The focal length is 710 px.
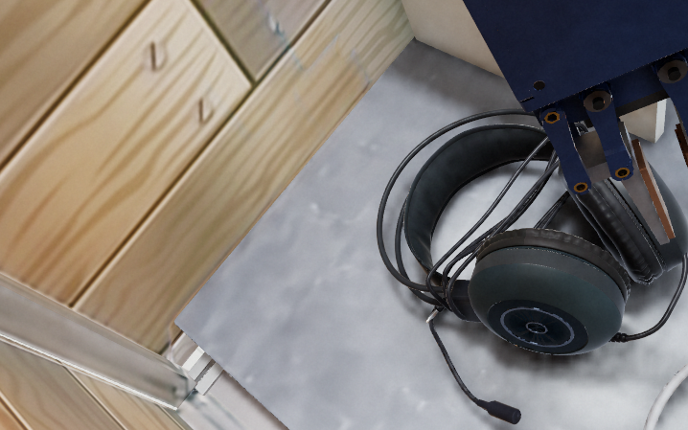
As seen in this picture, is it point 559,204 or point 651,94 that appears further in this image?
point 559,204

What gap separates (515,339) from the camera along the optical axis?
508mm

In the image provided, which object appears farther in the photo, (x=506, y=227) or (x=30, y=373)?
(x=506, y=227)

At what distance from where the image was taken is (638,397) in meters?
0.495

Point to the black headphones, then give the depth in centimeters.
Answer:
(538, 292), 45.2 centimeters

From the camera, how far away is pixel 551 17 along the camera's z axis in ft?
0.828

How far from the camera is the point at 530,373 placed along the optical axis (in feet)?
1.743

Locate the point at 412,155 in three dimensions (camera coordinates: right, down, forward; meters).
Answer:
(0.060, -0.051, 0.621)

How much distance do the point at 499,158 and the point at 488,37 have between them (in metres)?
0.347

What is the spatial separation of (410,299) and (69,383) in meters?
0.273

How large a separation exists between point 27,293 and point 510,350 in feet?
1.177

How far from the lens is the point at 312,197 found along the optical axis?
681 millimetres

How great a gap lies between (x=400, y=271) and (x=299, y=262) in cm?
10.6

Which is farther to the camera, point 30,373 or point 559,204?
point 559,204

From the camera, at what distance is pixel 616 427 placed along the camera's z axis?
0.492 metres

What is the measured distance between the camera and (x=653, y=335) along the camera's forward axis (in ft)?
1.676

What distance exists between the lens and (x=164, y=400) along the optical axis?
26.29 inches

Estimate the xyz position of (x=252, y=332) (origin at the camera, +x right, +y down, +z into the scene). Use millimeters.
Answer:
(-82, 106, 638)
